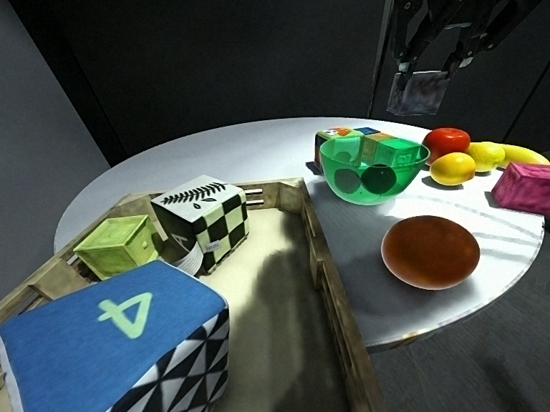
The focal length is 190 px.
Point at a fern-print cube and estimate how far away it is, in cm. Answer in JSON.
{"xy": [204, 227], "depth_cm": 19.1}
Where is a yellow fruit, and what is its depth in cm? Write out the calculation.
Location: (457, 174)
Edges: (452, 153), (452, 185)
Apparent size = 185 - 153 = 32 px
Real size ≈ 5.4 cm
Distance = focal length * real size / apparent size = 190 * 5.4 / 32 = 32.1 cm
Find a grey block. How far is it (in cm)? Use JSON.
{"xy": [420, 89], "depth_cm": 27.6}
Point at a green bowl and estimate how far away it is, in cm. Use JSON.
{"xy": [403, 160], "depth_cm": 32.1}
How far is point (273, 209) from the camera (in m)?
0.32
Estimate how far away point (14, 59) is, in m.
0.55
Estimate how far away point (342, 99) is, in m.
1.16
